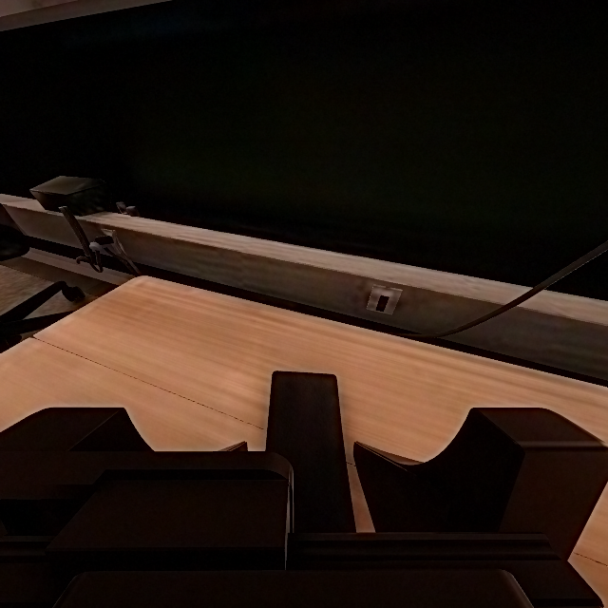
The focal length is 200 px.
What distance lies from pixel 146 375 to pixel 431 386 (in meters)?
0.287

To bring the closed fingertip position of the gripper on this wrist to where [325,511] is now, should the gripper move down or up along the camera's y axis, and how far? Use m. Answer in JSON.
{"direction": "down", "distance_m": 0.019}

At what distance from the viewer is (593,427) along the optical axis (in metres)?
0.169

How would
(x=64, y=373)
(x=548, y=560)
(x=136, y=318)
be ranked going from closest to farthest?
(x=548, y=560) → (x=64, y=373) → (x=136, y=318)

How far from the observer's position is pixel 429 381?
19.8cm

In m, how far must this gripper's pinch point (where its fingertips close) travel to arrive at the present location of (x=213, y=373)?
0.117

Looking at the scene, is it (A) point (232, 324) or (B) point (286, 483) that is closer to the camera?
(B) point (286, 483)

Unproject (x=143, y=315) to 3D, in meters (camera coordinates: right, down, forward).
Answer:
(-0.214, 0.016, 0.262)

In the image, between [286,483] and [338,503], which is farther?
[338,503]

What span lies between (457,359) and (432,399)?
65 mm

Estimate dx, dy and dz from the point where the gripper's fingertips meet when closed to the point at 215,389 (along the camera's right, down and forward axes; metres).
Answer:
(-0.084, -0.015, 0.055)

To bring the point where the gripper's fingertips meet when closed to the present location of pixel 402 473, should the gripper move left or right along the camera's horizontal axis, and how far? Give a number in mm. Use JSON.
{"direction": "right", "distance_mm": 39}

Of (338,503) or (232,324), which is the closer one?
(338,503)

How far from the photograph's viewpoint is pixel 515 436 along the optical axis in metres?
0.038

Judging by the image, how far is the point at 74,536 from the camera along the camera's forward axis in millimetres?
25

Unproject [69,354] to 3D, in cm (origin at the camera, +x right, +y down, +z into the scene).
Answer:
(-25.9, 5.6, 21.6)

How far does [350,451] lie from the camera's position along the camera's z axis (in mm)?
154

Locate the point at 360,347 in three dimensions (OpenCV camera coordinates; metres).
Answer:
(0.066, 0.050, 0.228)

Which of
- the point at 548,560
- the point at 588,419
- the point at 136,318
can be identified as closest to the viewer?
the point at 548,560

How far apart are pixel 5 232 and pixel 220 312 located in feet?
1.905

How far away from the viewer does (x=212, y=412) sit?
17.4 centimetres

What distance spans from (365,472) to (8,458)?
0.135 meters

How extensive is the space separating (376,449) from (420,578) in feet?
0.328

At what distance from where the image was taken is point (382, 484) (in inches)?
3.54

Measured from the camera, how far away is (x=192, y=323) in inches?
9.94

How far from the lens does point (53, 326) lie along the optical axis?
0.808 feet

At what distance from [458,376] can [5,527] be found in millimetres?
272
